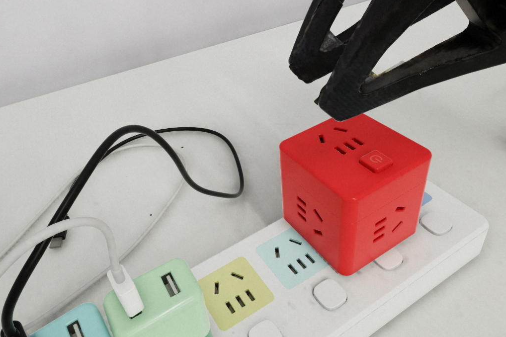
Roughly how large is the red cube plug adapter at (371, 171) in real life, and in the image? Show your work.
True size ≈ 8.7 cm
Edge pixels: (290, 225), (415, 142)
Size in pixels = √((415 − 290)² + (225 − 142)²) = 150 px
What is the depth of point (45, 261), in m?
0.293
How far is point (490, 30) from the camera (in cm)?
14.1
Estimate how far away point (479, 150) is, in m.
0.337
